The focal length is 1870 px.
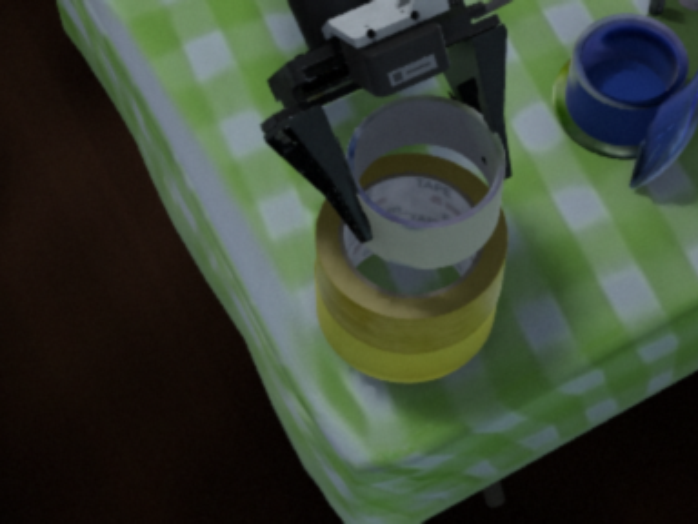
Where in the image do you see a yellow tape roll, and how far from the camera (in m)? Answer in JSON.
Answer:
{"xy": [344, 290], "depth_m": 1.027}

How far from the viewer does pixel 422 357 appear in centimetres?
106.6

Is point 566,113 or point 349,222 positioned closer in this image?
point 349,222

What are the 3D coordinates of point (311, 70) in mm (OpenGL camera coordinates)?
(-19, 99, -963)

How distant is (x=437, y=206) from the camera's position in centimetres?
108.5

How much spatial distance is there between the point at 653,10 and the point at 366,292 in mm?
323

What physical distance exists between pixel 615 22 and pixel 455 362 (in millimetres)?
246

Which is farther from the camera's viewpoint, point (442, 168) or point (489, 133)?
point (442, 168)

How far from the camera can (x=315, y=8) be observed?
97.5 cm

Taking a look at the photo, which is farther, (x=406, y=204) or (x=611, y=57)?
(x=611, y=57)

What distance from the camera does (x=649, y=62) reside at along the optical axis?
3.916ft

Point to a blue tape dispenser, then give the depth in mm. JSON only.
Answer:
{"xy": [637, 115], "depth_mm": 1141}

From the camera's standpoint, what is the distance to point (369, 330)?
1041 mm

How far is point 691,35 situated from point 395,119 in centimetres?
28.8

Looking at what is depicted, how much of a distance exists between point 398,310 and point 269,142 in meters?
0.115

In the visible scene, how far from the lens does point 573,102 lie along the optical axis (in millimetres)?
1168

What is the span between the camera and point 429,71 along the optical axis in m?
0.910

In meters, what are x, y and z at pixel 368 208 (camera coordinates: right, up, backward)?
(0.010, 0.028, -0.974)

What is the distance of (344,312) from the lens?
1043 mm
